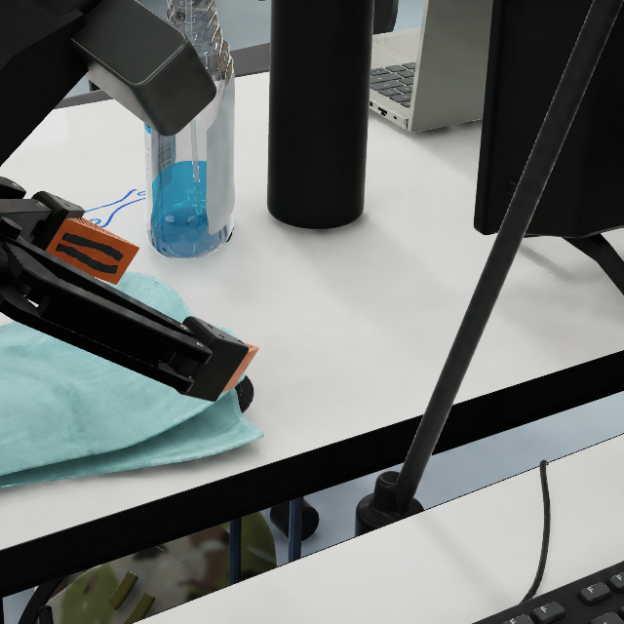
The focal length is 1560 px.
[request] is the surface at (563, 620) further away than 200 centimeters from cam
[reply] no
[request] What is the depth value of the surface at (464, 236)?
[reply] 120.9 centimeters
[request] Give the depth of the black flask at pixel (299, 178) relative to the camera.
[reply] 118.8 centimeters
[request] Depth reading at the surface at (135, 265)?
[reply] 114.5 centimeters
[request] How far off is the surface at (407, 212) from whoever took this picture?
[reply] 124.7 centimeters
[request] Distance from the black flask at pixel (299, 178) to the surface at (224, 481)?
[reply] 35.2 centimeters
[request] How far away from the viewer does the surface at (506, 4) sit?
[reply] 103.5 centimeters
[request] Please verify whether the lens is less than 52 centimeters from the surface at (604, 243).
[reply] no
